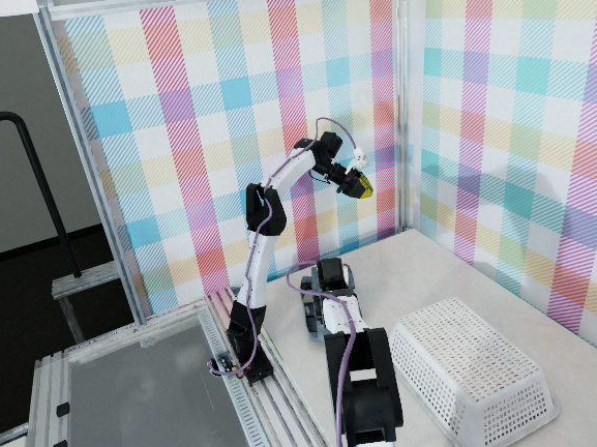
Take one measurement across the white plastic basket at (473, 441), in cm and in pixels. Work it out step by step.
Physical size ~ 25.0 cm
Edges: (425, 409), (510, 341)
Size in pixels = sqrt((510 - 425)**2 + (409 - 341)**2) = 109 px
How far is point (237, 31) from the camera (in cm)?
119.5
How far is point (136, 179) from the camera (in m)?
1.206
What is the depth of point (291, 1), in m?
1.235
